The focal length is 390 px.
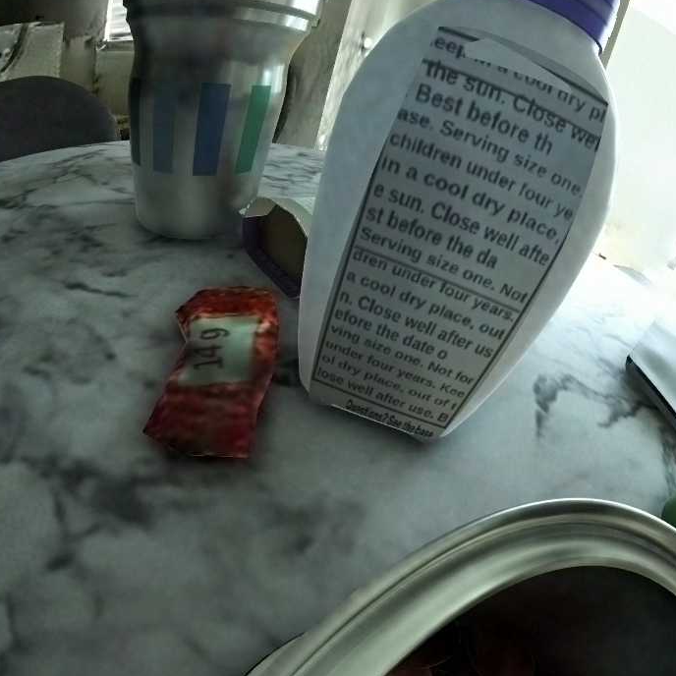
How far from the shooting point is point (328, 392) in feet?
0.378

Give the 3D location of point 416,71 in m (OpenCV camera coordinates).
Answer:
(0.015, -0.050, 0.061)

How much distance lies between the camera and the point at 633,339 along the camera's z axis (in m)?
0.227

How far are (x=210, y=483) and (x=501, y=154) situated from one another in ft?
0.335

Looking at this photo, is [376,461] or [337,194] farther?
[376,461]

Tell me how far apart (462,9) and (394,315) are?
71 millimetres

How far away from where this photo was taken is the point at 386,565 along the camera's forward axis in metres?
0.087

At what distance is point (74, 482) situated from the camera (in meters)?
0.081

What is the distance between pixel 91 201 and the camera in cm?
19.0

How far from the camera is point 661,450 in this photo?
0.145 metres

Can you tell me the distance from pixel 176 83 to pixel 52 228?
10.5cm

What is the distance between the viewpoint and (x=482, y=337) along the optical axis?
3.51 inches

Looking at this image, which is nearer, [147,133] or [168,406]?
[168,406]

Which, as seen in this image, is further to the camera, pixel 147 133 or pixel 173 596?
pixel 147 133

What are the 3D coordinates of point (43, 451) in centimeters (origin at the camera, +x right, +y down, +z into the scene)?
(-8.2, 3.1, 8.4)

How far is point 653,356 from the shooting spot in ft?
0.605

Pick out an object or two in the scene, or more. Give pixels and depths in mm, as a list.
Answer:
- small red wrapper [208,418]: 96 mm
- white bottle [426,192]: 74 mm
- grey metal cup [210,141]: 143 mm

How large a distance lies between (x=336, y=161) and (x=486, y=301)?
0.045m
